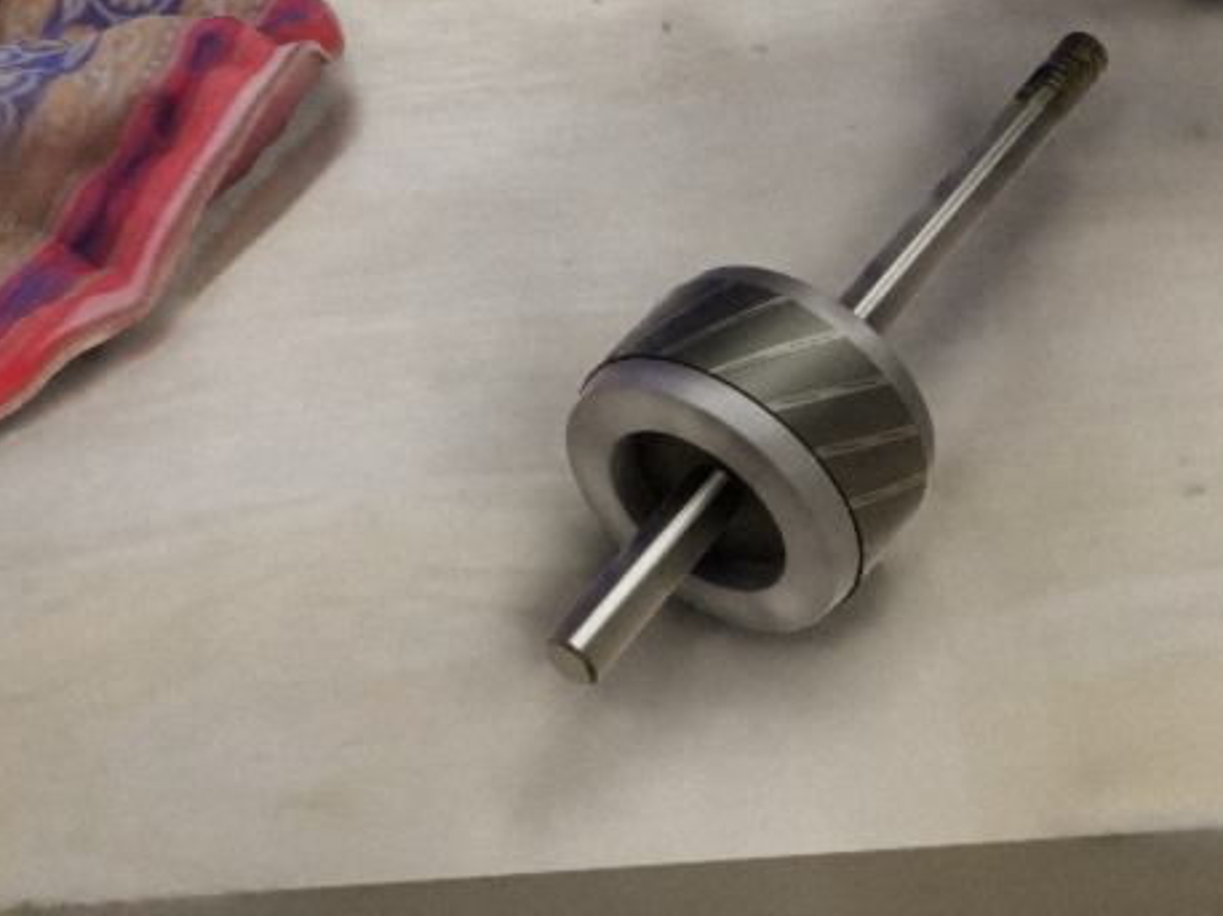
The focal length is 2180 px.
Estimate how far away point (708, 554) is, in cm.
29.7
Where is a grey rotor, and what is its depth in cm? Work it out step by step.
Position in the image: (732, 412)
Opposite edges: (729, 264), (934, 454)
Size in pixels = sqrt((934 - 729)^2 + (454 - 264)^2) = 280 px
True size: about 3.7 cm
Depth = focal length * true size / size in pixels = 2180 * 3.7 / 280 = 28.8 cm
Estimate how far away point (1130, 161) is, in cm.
35.9
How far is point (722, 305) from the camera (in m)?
0.279
